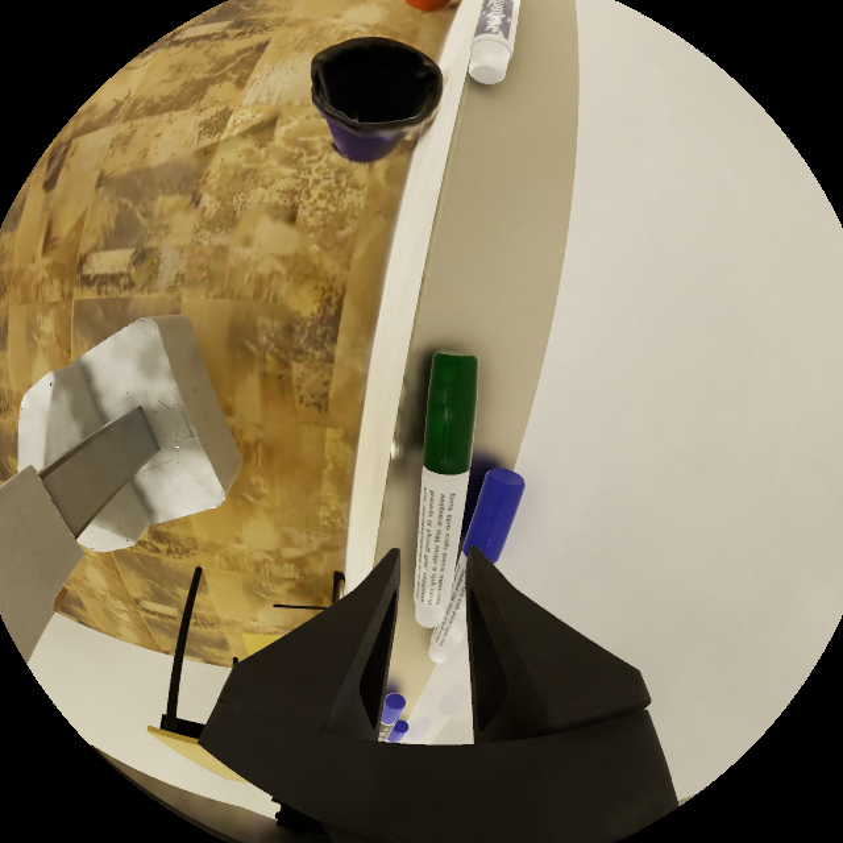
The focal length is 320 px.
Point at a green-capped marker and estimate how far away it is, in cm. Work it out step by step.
Pixel: (431, 601)
Edge pixels: (417, 546), (458, 550)
Size in the image = √((458 − 417)² + (550 − 546)²) = 41 px
Actual size ≈ 1.7 cm
Distance from the camera = focal length × actual size / size in the image = 320 × 1.7 / 41 = 13.3 cm
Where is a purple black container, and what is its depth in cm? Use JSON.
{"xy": [368, 84], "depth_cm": 50.9}
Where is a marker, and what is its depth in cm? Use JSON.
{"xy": [480, 67], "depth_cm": 6.6}
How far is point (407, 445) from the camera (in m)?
0.123
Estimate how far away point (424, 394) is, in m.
0.117
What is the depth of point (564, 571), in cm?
9.8
